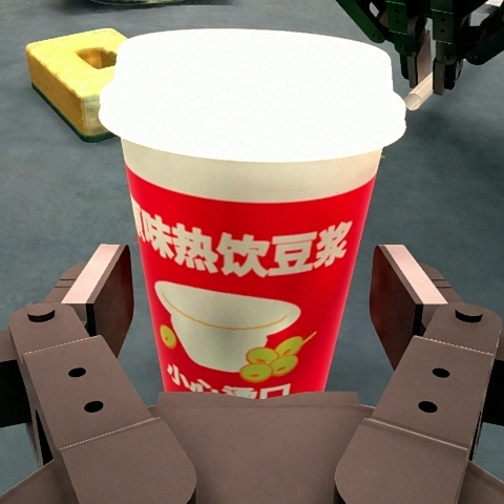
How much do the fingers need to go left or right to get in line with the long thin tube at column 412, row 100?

right by 4.4 inches

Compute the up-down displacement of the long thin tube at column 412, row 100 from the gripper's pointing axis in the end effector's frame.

up by 0.7 inches

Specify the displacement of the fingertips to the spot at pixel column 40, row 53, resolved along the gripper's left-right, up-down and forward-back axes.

left by 5.8 inches, up by 1.8 inches, forward by 11.4 inches

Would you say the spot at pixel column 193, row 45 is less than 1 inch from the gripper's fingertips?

no

